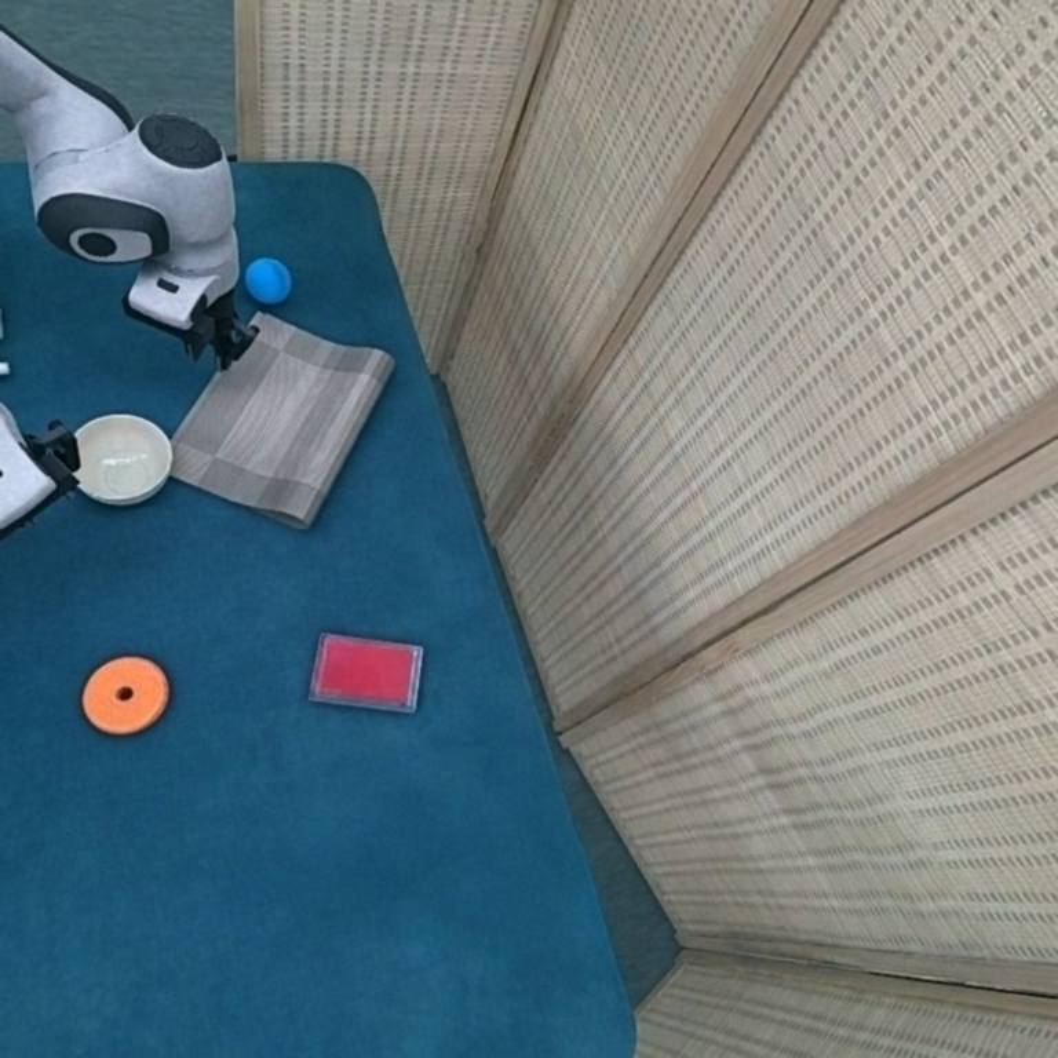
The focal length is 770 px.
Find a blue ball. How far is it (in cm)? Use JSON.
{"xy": [272, 277], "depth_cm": 111.7}
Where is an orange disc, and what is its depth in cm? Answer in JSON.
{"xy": [101, 699], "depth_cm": 87.1}
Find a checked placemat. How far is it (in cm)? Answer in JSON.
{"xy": [237, 434], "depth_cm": 105.9}
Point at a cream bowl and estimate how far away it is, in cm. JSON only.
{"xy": [141, 453], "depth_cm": 100.3}
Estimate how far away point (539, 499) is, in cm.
160.9
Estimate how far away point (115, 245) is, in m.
0.74
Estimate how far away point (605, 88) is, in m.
1.15
